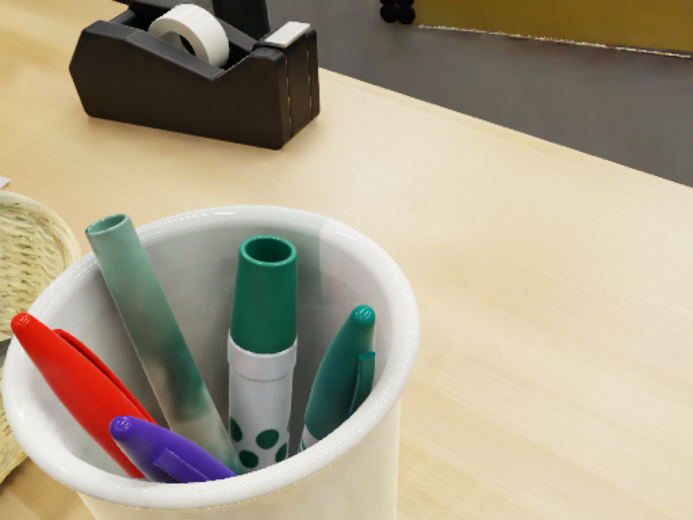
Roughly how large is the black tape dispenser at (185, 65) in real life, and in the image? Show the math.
Physical span ≈ 14.0 cm
Edges: (75, 45), (319, 90)
Span in the image = √((319 − 75)² + (90 − 45)²) = 248 px
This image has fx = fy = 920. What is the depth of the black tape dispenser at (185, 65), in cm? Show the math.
Distance = focal length × physical span / span in the image = 920 × 14.0 / 248 = 51.9 cm
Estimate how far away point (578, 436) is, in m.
0.34
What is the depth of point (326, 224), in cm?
22.9
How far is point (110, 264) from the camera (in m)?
0.22
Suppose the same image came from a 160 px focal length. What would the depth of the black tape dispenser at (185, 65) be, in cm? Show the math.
Distance = focal length × physical span / span in the image = 160 × 14.0 / 248 = 9.0 cm
